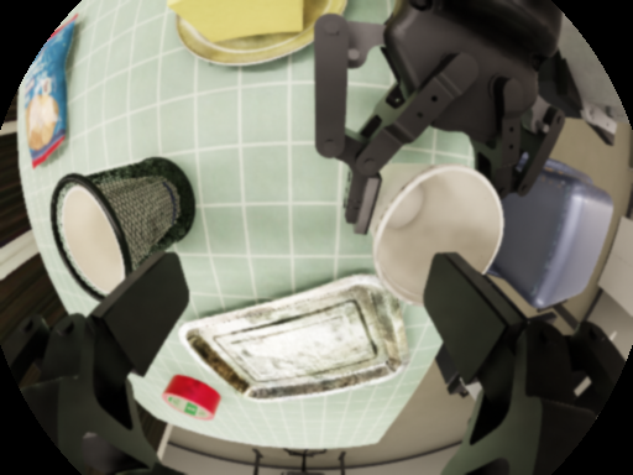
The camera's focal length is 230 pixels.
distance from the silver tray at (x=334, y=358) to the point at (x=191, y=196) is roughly 9.4 inches
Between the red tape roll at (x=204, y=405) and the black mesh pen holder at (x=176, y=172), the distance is 13.6 inches.
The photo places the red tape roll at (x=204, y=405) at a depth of 10.6 inches.
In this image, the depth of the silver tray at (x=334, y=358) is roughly 10.1 inches.
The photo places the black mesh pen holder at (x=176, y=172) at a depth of 6.3 inches.
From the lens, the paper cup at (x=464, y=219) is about 4.8 inches away.
